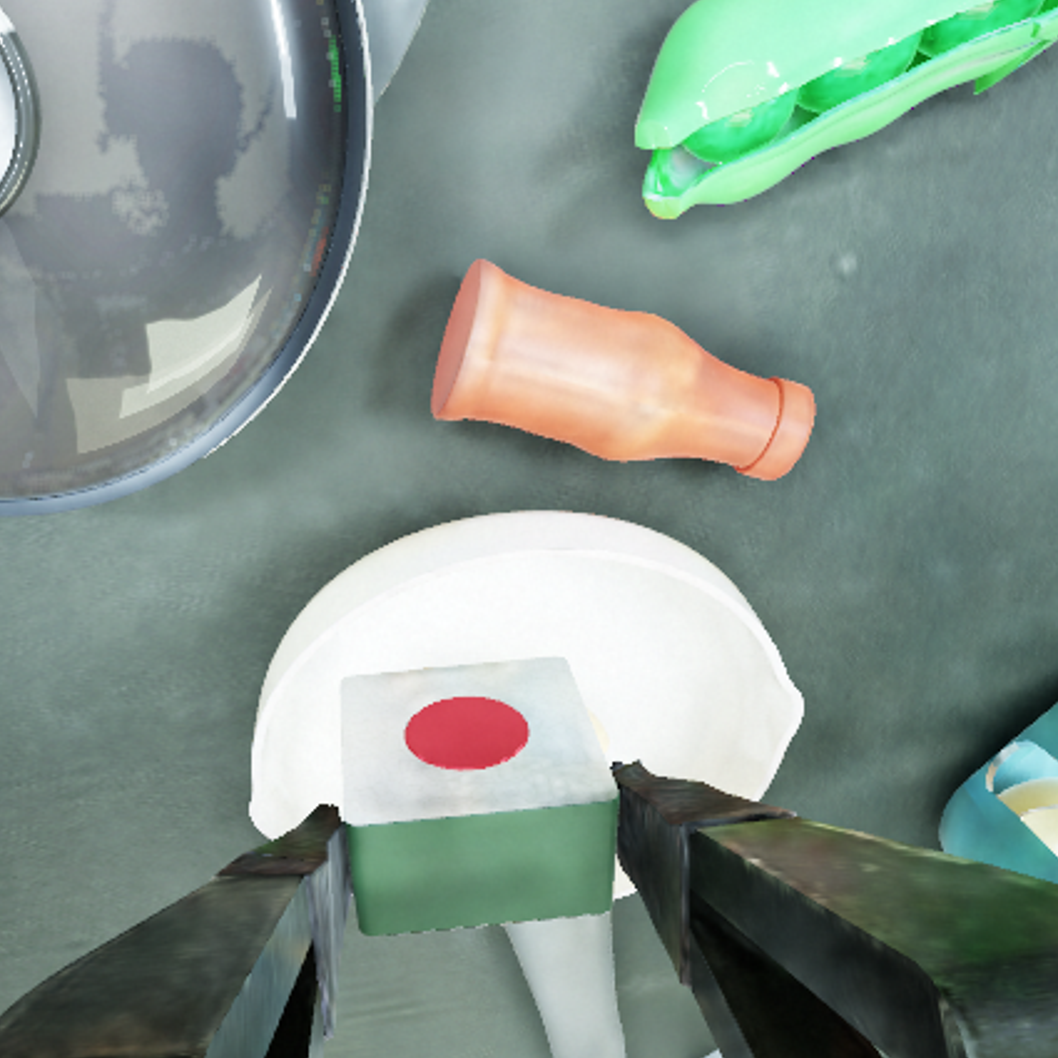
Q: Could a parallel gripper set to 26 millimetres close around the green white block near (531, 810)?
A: No.
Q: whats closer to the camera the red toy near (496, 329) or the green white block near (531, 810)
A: The green white block.
